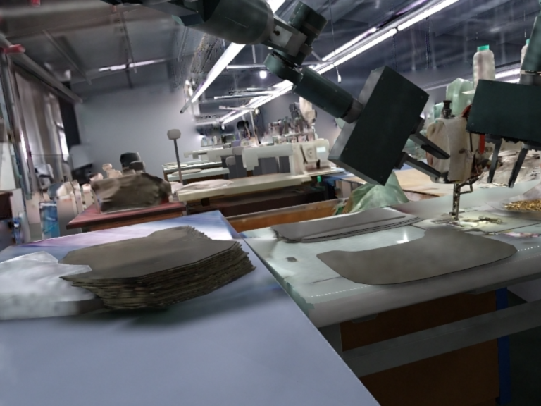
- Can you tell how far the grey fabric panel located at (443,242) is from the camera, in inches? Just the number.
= 29.4
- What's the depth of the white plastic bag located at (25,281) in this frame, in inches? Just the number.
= 25.7
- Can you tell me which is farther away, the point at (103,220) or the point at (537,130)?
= point at (103,220)
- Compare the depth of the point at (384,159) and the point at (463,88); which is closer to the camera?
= point at (384,159)
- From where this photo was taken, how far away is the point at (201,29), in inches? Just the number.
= 13.9
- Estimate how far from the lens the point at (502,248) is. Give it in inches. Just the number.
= 26.6
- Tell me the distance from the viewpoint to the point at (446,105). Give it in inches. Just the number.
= 33.1
